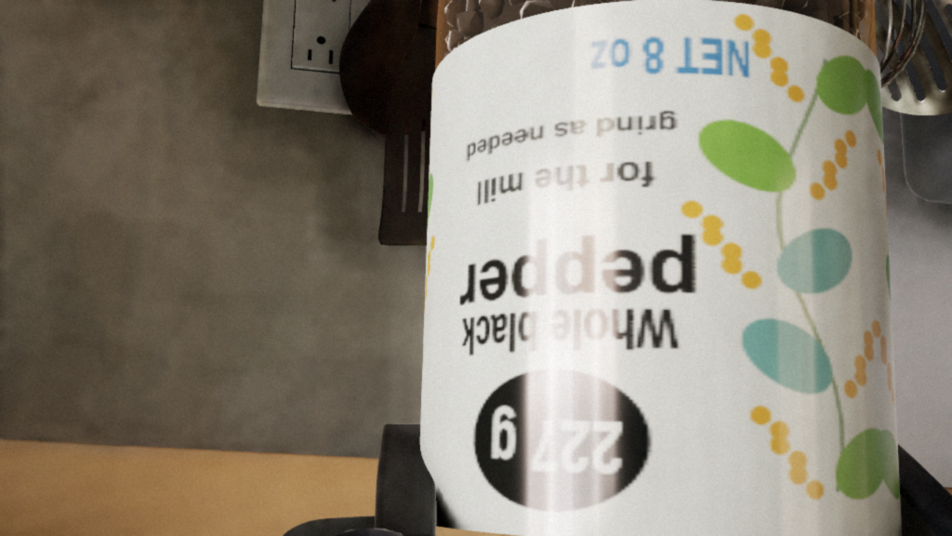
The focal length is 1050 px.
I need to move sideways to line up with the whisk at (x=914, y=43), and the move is 18.6 cm to the right.
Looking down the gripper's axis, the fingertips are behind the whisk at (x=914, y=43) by 33.0 cm.
